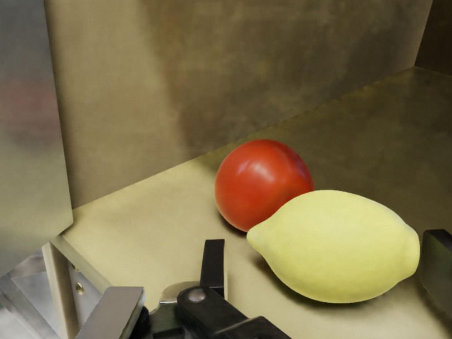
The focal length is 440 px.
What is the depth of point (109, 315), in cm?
10.2
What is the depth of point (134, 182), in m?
0.22
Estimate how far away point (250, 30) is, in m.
0.24
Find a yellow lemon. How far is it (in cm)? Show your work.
Pixel: (345, 257)
Opposite edges: (286, 284), (389, 209)
Span in the image = √((389 − 286)² + (284 − 209)²) = 127 px
True span ≈ 4.4 cm
Distance = focal length × true span ÷ span in the image = 440 × 4.4 ÷ 127 = 15.2 cm
